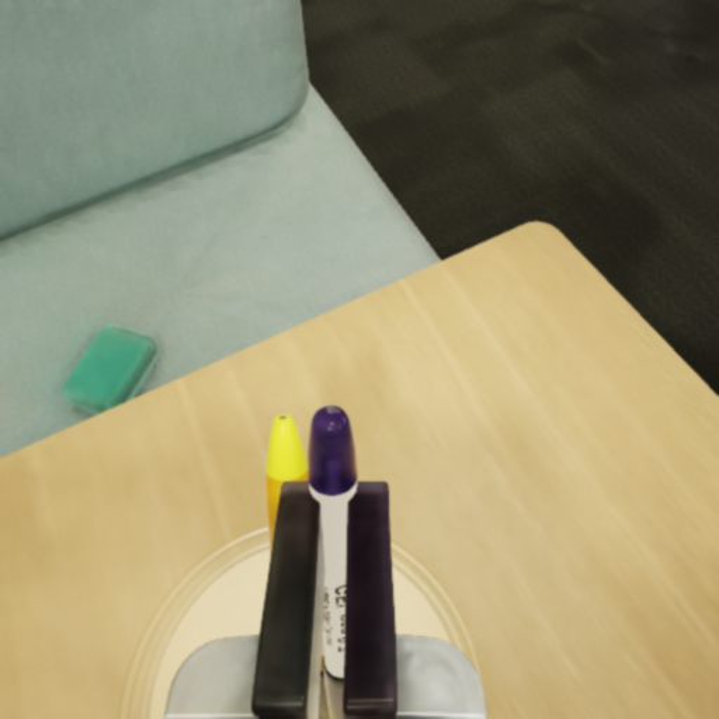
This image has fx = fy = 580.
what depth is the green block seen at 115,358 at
The camera is 0.596 metres from the green block seen at 115,358.

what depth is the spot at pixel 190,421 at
0.275 metres or so.

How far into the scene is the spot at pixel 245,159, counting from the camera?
That's 0.776 metres.

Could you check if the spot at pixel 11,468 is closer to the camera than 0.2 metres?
no

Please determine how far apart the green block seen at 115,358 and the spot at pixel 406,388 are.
Roughly 0.417 metres.

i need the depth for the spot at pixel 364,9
1.737 metres from the camera.

